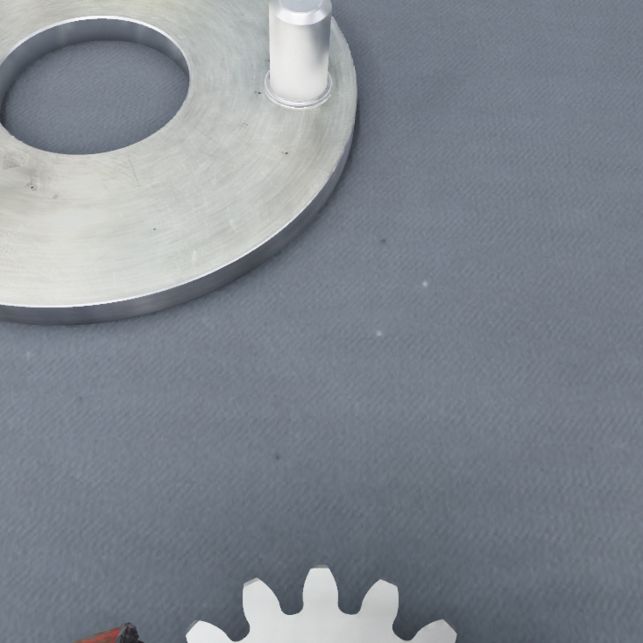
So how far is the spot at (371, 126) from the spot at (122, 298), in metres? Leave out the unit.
0.083

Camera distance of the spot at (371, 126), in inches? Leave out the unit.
7.9

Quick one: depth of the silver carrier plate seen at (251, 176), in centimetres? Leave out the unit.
17.9

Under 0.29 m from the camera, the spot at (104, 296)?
Yep.

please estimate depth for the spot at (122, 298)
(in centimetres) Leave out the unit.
16.0

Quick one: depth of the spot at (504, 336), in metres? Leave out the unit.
0.169

